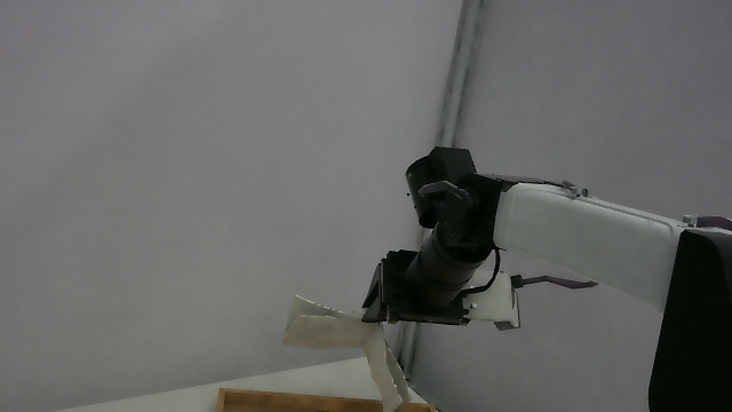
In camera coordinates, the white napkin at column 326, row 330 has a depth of 0.791 m.
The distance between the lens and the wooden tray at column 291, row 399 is 0.824 m.
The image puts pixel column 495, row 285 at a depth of 0.702 m.
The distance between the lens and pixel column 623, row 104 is 0.745 m.
